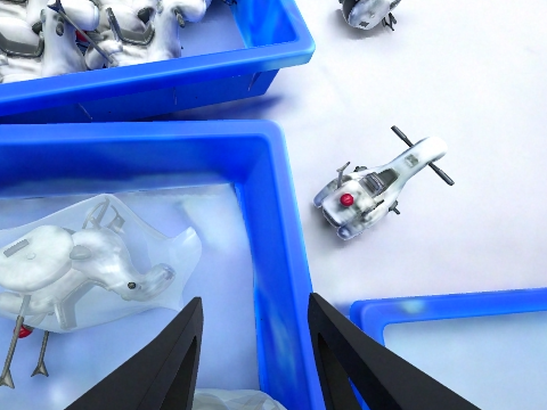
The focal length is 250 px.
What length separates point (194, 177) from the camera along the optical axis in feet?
0.81

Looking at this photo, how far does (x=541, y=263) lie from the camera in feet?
1.24

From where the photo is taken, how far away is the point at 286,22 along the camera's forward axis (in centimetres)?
26.1

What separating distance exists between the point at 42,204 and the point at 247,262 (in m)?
0.21

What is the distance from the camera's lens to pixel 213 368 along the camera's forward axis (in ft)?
0.73

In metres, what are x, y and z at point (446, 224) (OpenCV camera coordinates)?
(0.212, 0.026, 0.353)

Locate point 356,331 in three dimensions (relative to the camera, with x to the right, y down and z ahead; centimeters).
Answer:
(2.2, 3.6, 7.4)

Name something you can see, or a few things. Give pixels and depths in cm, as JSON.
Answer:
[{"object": "white toy motorbike", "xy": [21, 65], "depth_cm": 18.4}, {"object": "bagged toy motorbike", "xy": [103, 235], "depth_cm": 16.2}, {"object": "blue tray", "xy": [374, 317], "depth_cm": 19.6}]

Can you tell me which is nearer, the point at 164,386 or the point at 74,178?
the point at 164,386

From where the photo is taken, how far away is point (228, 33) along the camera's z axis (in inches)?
13.13

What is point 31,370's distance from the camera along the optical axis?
0.584 feet

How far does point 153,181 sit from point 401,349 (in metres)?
0.32

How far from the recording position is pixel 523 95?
0.47m

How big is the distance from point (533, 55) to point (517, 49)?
0.03m

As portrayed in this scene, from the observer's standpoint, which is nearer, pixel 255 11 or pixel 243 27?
pixel 255 11

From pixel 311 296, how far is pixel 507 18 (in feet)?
2.25

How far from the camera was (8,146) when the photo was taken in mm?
150

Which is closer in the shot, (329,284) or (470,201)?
(329,284)
